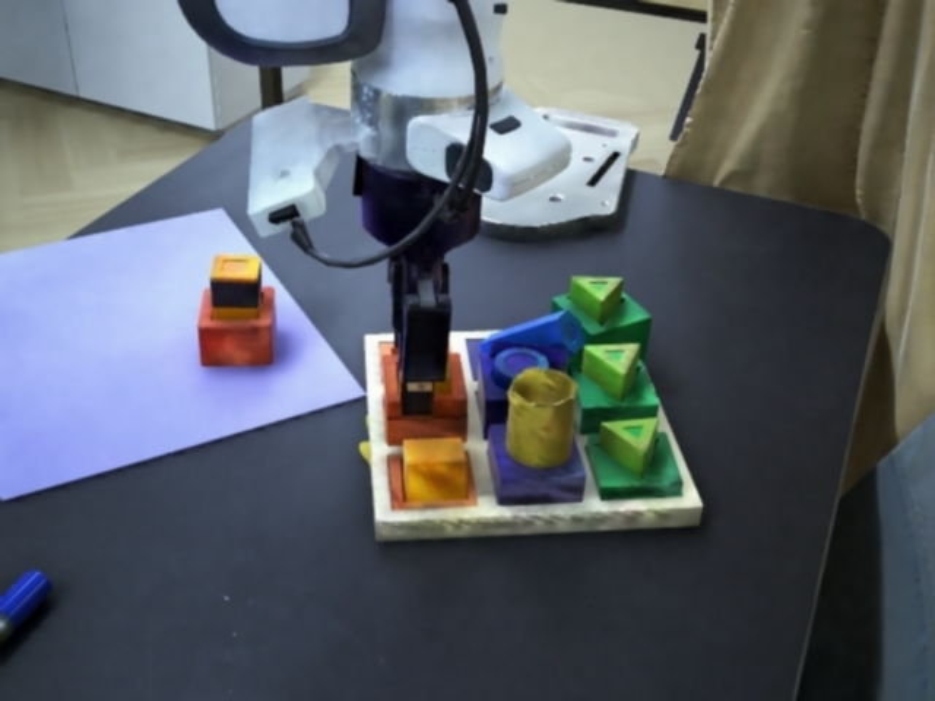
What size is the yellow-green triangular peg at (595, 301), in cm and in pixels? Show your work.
True span ≈ 3.8 cm
Endpoints: (569, 300), (620, 302)
Apparent span = sqrt((620 - 569)^2 + (302 - 300)^2) = 51 px
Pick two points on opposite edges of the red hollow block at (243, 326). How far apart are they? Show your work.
True span ≈ 5.9 cm
Endpoints: (197, 326), (276, 326)
Apparent span = 276 - 197 = 79 px
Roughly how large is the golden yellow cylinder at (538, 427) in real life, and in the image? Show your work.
True span ≈ 6.3 cm
Endpoints: (534, 467), (545, 368)
Apparent span = sqrt((545 - 534)^2 + (467 - 368)^2) = 100 px
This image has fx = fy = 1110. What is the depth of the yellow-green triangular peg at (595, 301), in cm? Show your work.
Distance = focal length * true span / apparent span = 1110 * 3.8 / 51 = 82.7 cm
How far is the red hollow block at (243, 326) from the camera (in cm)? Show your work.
Distance = focal length * true span / apparent span = 1110 * 5.9 / 79 = 82.9 cm
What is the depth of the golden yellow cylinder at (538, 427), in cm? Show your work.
Distance = focal length * true span / apparent span = 1110 * 6.3 / 100 = 69.9 cm
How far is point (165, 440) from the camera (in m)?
0.772
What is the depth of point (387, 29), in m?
0.583
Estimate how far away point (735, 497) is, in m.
0.749
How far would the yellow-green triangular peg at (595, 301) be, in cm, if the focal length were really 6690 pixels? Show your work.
Distance = focal length * true span / apparent span = 6690 * 3.8 / 51 = 498.5 cm
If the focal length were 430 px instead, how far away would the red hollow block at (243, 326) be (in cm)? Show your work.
Distance = focal length * true span / apparent span = 430 * 5.9 / 79 = 32.1 cm
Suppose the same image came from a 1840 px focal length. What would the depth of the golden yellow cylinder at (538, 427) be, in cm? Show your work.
Distance = focal length * true span / apparent span = 1840 * 6.3 / 100 = 115.9 cm
